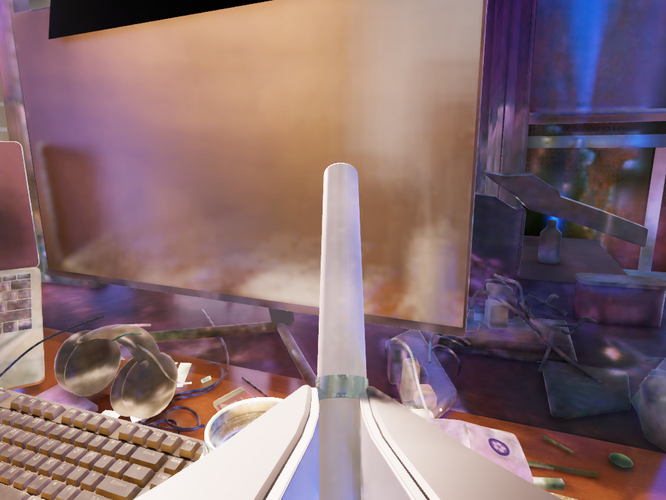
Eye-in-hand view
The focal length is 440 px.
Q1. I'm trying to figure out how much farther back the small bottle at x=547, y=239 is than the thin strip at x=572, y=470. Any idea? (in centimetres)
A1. 85.8 cm

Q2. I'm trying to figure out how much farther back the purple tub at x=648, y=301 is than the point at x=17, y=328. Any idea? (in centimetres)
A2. 16.1 cm

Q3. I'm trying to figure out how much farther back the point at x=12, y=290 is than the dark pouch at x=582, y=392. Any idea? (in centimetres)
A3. 9.6 cm

